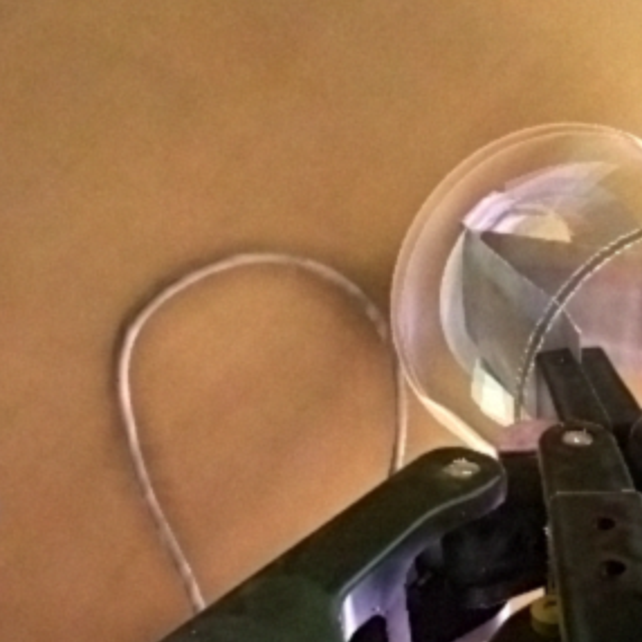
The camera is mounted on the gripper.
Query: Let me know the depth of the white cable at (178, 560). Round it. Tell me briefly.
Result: Maybe 9in.
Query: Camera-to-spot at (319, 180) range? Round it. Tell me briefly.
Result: I'd say 9in.
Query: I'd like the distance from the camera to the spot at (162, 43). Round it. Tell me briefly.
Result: Maybe 9in.
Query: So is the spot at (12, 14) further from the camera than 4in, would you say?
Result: yep
